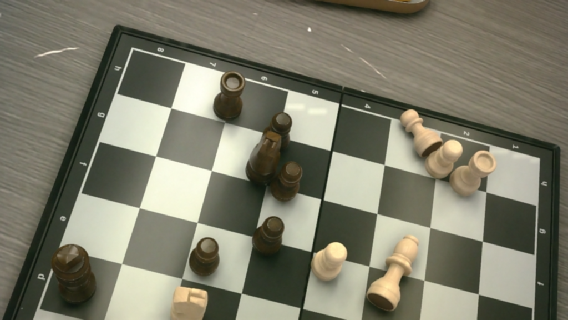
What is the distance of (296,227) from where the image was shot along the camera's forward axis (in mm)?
388

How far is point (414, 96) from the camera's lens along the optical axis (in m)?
0.459

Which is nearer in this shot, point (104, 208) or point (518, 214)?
point (104, 208)

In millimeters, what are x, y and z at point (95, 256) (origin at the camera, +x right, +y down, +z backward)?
(-96, 49, -361)

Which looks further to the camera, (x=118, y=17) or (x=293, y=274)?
(x=118, y=17)

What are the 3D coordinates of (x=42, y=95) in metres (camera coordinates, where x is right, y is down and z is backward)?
(-0.140, -0.037, -0.412)

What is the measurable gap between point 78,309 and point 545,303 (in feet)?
0.825

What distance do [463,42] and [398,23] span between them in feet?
0.155

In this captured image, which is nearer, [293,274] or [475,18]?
[293,274]

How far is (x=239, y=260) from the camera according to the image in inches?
14.72

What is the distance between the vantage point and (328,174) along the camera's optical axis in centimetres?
40.5

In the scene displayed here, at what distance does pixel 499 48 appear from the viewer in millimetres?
489

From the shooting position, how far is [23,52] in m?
0.422

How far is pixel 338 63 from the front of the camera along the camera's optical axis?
0.459 metres

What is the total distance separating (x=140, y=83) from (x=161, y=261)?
0.107m

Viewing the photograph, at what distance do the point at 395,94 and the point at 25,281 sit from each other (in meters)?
0.248

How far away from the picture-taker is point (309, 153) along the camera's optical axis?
1.339ft
